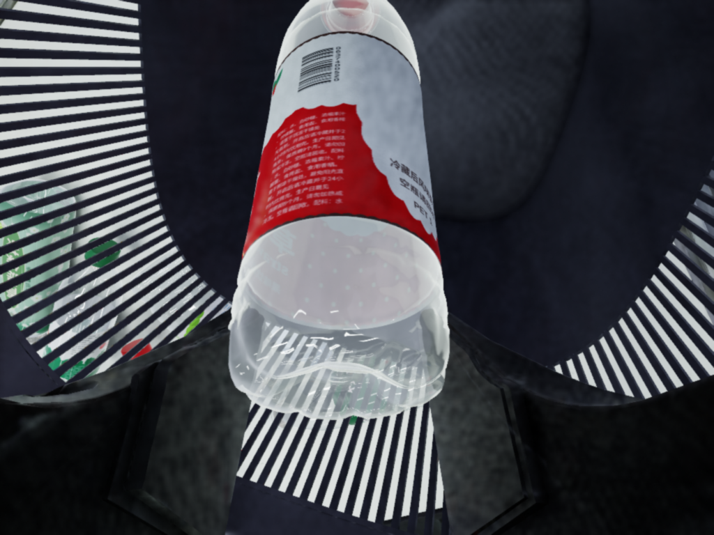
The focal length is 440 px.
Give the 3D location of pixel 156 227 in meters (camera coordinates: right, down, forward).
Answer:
(-0.099, -0.020, 0.218)

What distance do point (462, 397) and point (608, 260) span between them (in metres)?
0.15

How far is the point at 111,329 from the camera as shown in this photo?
18.5 cm

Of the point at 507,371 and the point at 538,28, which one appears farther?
the point at 538,28

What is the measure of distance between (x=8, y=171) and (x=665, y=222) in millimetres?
607

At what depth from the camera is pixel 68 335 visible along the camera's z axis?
1.594 feet

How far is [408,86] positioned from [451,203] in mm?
231

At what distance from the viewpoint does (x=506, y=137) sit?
0.35 m

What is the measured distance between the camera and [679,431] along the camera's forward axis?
43 mm

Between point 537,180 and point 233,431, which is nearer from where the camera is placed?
point 233,431

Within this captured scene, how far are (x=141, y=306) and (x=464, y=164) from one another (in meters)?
0.27

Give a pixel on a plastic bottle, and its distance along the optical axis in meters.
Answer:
[349, 191], 0.118 meters

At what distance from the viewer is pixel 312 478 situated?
165 mm

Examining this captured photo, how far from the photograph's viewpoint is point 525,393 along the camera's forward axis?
0.08 meters

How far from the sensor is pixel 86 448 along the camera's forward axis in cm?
6.2

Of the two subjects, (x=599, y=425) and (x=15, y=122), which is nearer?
(x=599, y=425)

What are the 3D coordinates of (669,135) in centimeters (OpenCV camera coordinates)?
(13.2, -5.6, 18.7)

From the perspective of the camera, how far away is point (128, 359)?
183mm
